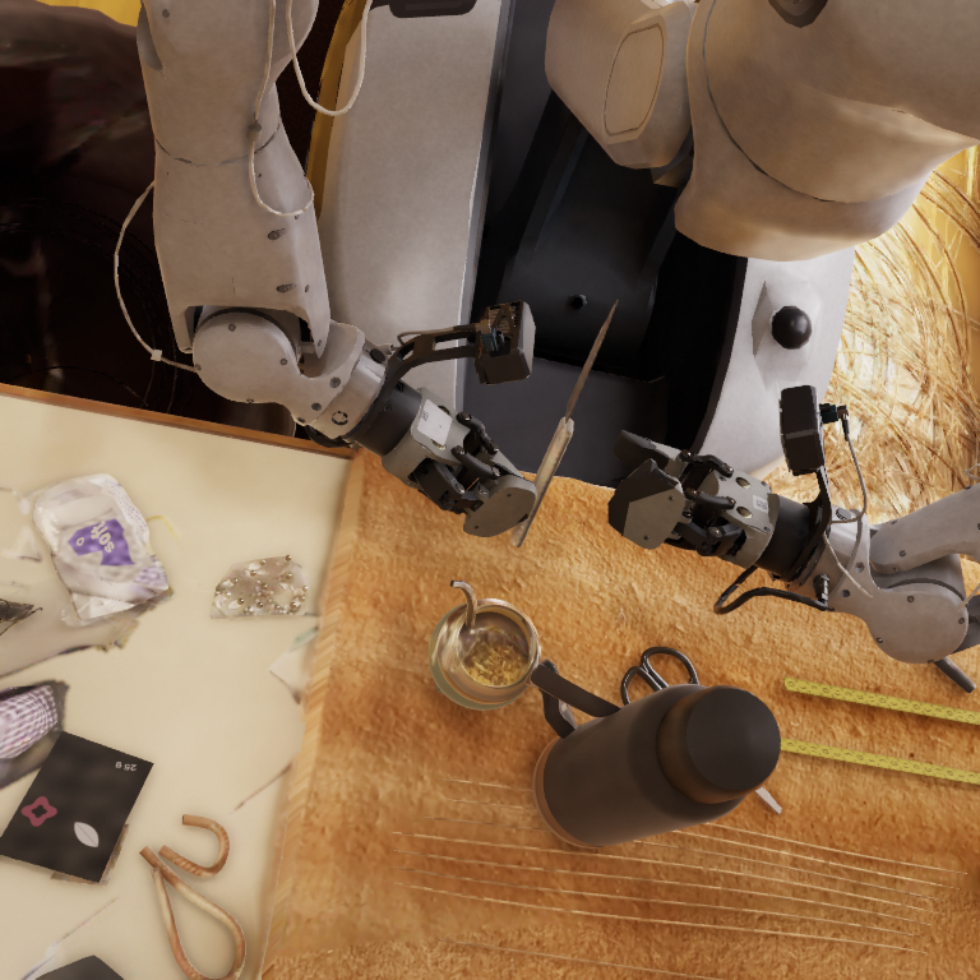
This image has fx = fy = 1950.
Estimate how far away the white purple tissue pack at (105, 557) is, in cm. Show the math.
Real size: about 11.0 cm
Opposite edges: (68, 479), (130, 608)
Size in the image = sqrt((130 - 68)^2 + (608 - 479)^2) = 143 px
Distance from the camera = focal length * real size / size in the image = 1950 * 11.0 / 143 = 150.0 cm
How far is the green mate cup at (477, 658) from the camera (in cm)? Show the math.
Real size: about 8.5 cm
Opposite edges: (456, 702), (505, 601)
Size in the image = sqrt((505 - 456)^2 + (702 - 601)^2) = 112 px
Distance from the camera = focal length * real size / size in the image = 1950 * 8.5 / 112 = 148.0 cm
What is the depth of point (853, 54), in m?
1.21
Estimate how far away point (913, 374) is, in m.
2.58
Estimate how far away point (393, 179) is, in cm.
205.1
